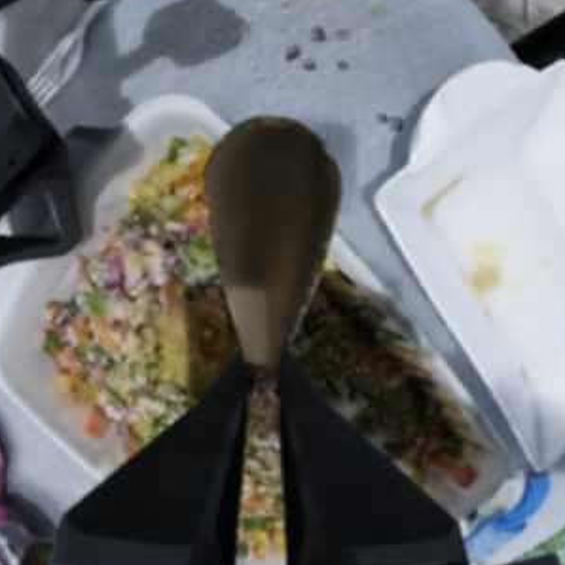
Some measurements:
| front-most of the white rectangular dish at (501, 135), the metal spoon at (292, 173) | metal spoon |
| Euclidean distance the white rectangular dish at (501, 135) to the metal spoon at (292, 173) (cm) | 18 |
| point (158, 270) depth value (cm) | 19 |
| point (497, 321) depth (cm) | 21 |
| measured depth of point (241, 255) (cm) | 6 |
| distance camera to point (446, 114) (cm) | 15 |
